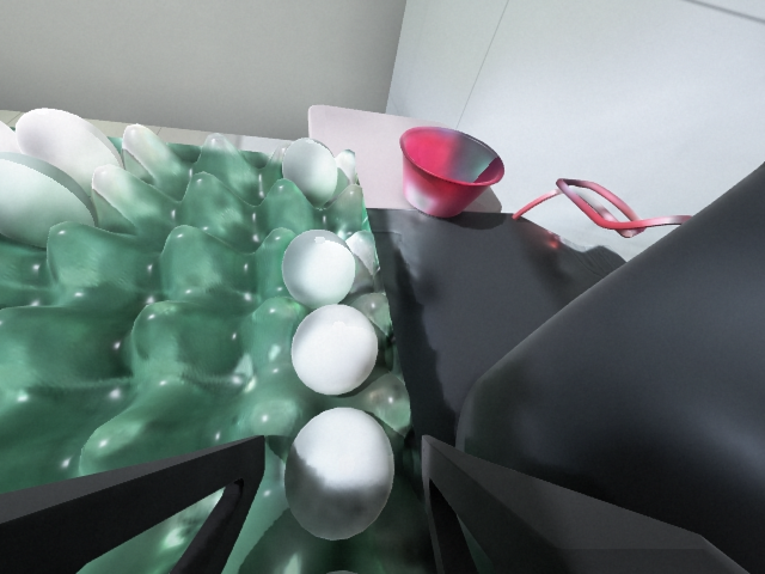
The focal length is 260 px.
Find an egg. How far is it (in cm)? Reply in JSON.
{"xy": [356, 470], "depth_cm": 8.5}
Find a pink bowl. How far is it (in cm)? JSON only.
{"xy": [454, 169], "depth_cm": 40.2}
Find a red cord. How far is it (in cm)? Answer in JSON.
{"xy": [598, 212], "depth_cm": 30.8}
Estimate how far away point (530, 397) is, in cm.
11.1
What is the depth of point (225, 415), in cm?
12.2
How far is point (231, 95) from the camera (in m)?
1.477
